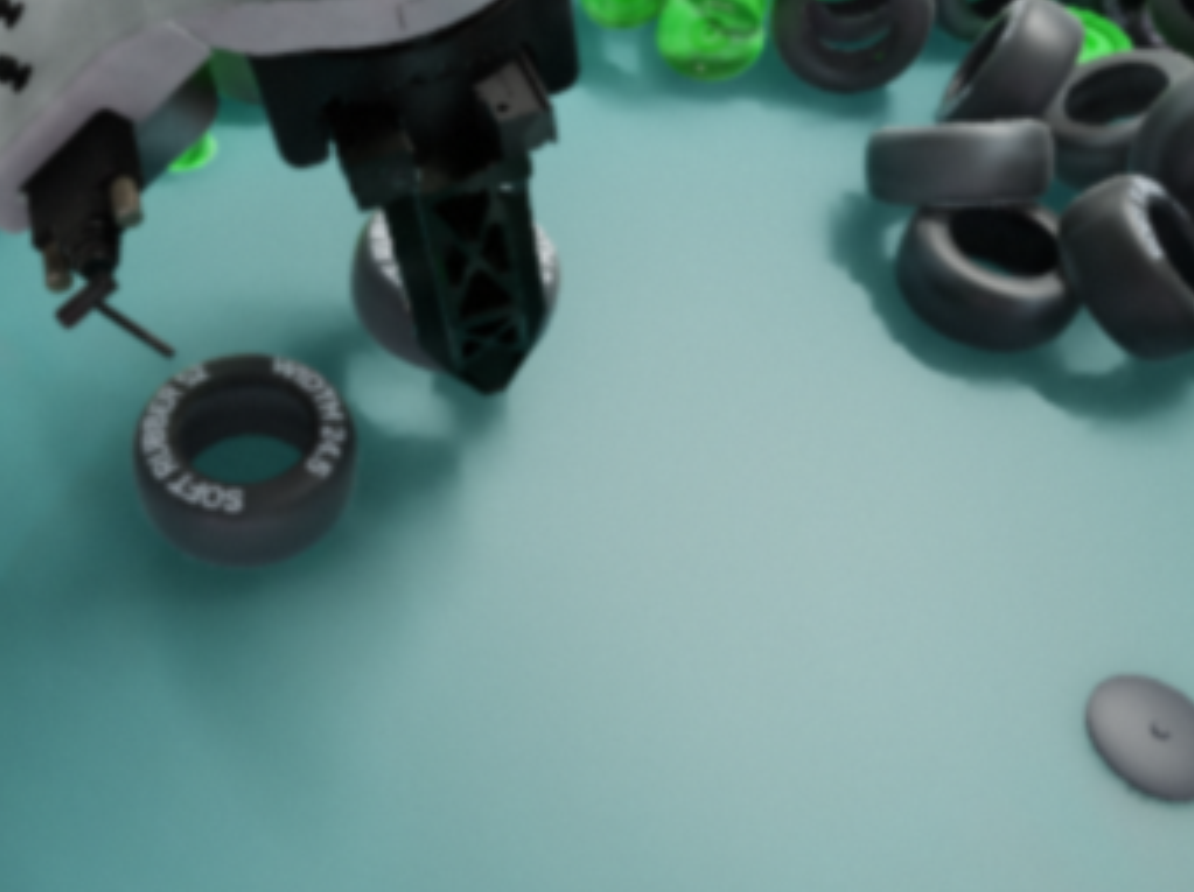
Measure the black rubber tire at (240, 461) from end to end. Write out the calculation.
Real size ≈ 4.8 cm
Opposite edges: (133, 475), (356, 447)
Size in pixels = √((356 − 133)² + (475 − 447)²) = 225 px
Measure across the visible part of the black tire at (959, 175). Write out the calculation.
Real size ≈ 2.2 cm
Opposite edges: (957, 123), (961, 206)
Size in pixels = √((961 − 957)² + (206 − 123)²) = 83 px
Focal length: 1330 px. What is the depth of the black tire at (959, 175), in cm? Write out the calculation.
Distance from the camera = focal length × real size ÷ size in pixels = 1330 × 2.2 ÷ 83 = 35.3 cm
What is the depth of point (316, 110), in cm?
24.9
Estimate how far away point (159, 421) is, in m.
0.29
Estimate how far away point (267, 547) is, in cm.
28.3
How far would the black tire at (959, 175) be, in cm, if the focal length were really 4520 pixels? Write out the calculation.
Distance from the camera = focal length × real size ÷ size in pixels = 4520 × 2.2 ÷ 83 = 119.8 cm
